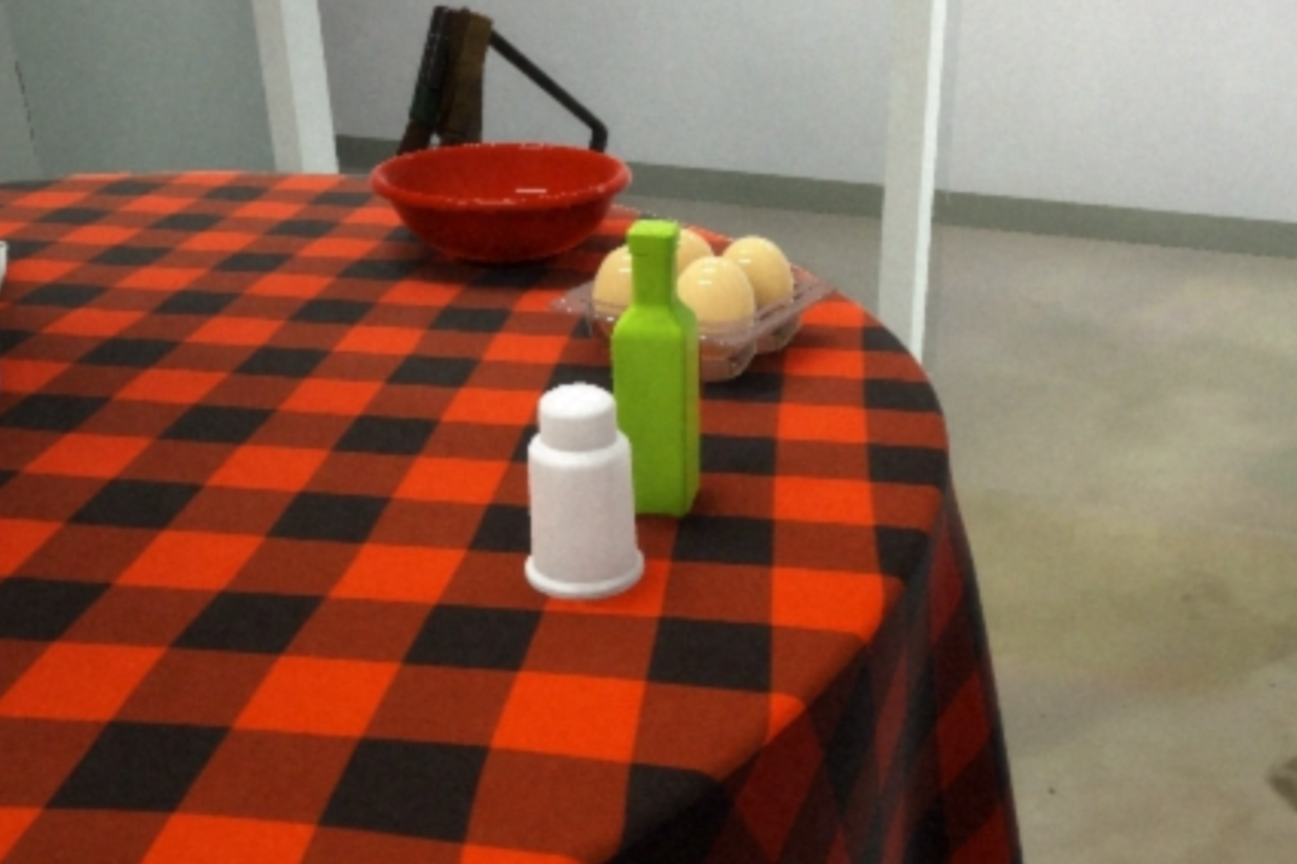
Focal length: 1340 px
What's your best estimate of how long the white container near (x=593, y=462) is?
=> roughly 79 mm
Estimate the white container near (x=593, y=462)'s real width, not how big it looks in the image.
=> roughly 36 mm
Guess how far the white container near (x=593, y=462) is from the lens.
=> roughly 472 mm
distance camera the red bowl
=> roughly 918 mm
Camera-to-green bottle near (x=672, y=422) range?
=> roughly 531 mm
